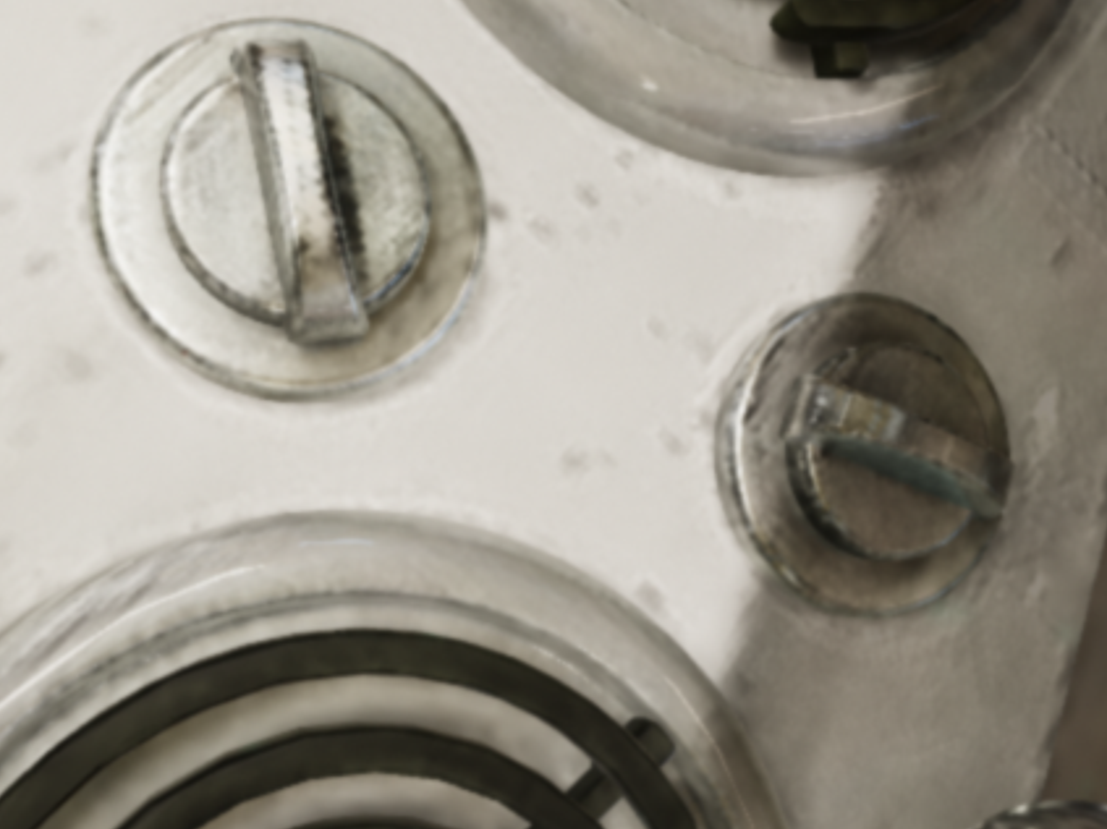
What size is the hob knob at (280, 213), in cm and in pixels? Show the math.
Actual span ≈ 3.5 cm
Endpoints: (212, 298), (375, 97)
Span in the image = √((375 − 212)² + (298 − 97)²) = 259 px
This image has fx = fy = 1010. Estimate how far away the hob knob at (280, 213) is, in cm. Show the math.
Depth = focal length × actual span / span in the image = 1010 × 3.5 / 259 = 13.6 cm
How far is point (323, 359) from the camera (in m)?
0.14
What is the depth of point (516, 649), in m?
0.14
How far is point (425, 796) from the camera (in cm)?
13.6
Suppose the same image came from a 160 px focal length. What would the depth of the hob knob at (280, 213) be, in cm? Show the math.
Depth = focal length × actual span / span in the image = 160 × 3.5 / 259 = 2.2 cm
